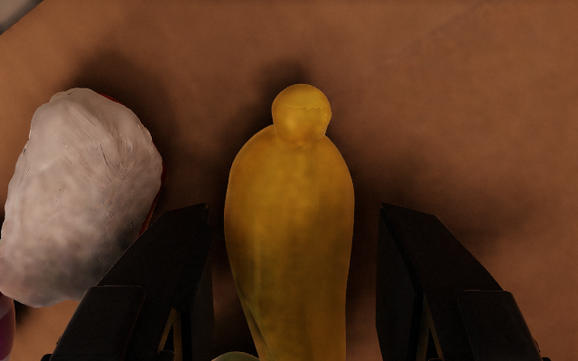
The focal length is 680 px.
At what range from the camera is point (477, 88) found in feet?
0.452

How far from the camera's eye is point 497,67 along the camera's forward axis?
136 millimetres

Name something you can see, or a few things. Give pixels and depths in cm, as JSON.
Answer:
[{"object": "yellow toy banana", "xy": [310, 219], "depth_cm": 12.3}]

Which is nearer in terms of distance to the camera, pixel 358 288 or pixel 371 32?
pixel 371 32

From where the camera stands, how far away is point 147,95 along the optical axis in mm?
140

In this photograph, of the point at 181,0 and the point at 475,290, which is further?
the point at 181,0

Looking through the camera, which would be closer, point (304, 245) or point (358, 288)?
point (304, 245)

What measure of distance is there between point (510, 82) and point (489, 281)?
0.160ft

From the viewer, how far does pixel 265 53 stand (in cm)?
13.7

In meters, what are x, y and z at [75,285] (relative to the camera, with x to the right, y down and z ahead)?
(-0.039, 0.019, 0.125)

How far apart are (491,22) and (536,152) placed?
2.9cm

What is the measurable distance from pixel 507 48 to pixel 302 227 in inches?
2.16

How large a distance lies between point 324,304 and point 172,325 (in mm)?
40

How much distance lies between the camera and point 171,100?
14.1 cm

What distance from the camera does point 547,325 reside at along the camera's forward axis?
0.515ft

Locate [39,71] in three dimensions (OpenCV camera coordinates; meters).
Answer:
(-0.051, -0.022, 0.139)

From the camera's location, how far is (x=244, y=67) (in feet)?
0.452

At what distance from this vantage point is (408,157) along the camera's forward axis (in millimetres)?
144
